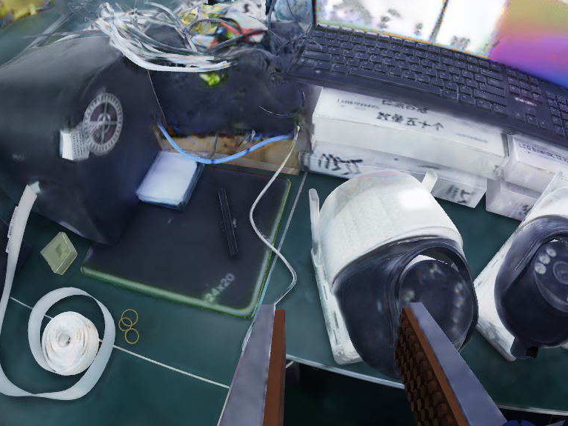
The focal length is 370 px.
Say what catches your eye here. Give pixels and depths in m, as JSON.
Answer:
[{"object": "black mat", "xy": [164, 241], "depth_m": 0.444}, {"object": "black rounded case", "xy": [101, 161], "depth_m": 0.384}, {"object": "black keyboard", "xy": [385, 73], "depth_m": 0.445}]

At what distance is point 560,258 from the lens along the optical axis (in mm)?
237

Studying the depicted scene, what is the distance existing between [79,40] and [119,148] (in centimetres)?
16.5

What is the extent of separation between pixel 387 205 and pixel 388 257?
0.038m

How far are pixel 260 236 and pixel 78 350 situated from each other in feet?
0.835

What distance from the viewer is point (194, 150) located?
52.3 cm

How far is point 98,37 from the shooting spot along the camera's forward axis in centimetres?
39.1

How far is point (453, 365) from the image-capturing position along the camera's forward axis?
0.076 metres

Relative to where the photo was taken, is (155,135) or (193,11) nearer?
(155,135)

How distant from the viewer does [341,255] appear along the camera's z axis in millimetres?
258

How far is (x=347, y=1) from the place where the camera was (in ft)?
1.522

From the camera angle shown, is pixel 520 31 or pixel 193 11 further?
pixel 193 11

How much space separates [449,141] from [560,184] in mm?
167

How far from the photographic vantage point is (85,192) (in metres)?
0.369

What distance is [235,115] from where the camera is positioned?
0.455 meters

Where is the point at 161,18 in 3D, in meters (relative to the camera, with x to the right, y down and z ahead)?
(-0.184, -0.292, 0.480)

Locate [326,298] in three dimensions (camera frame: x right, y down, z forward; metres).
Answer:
(0.047, 0.093, 0.393)

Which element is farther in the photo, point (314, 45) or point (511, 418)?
point (511, 418)
